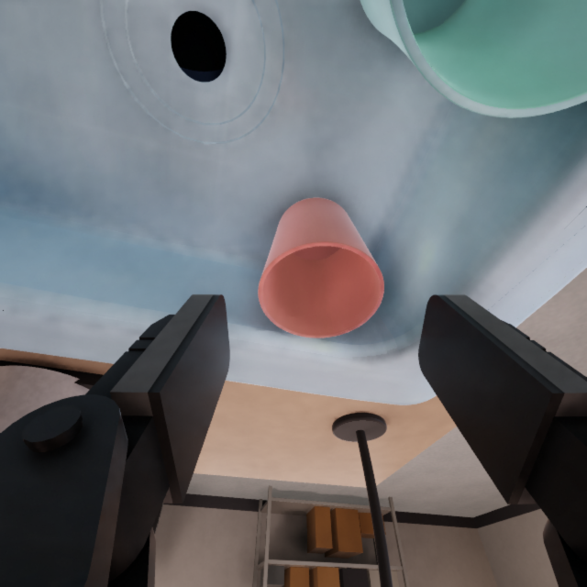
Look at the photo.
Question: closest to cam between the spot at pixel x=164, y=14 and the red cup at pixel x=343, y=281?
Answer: the spot at pixel x=164, y=14

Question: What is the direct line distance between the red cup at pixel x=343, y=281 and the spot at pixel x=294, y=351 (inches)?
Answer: about 1.5in

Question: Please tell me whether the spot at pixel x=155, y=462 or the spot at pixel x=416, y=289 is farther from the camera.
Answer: the spot at pixel x=416, y=289

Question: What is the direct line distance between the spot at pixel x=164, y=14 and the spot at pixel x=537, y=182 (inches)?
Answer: about 4.7in

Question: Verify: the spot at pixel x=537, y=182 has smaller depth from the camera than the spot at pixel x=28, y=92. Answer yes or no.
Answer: yes

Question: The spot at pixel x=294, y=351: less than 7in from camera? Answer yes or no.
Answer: yes

